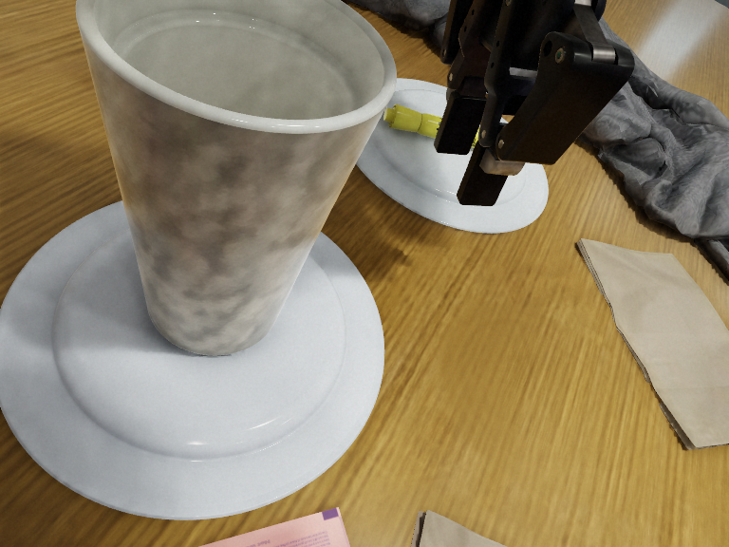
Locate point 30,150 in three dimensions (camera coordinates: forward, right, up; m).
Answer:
(0.290, -0.194, 0.071)

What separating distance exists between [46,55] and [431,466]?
363 millimetres

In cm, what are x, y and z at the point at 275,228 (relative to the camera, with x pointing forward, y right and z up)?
(16.0, -2.8, 1.4)

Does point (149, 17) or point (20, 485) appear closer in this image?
point (149, 17)

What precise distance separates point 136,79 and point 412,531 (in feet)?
0.69

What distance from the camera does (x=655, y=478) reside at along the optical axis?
0.938ft

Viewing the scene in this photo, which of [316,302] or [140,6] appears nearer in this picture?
[140,6]

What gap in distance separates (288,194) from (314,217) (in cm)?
2.4

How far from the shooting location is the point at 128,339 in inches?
9.05

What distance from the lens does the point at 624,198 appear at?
0.46 metres

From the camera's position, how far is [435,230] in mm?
356

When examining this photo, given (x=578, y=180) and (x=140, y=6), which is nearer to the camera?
(x=140, y=6)

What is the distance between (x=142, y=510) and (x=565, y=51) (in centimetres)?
23.8

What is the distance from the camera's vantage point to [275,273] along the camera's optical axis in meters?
0.19

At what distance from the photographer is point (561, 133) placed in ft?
0.68

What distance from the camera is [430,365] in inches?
11.24

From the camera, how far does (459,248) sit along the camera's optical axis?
0.35m
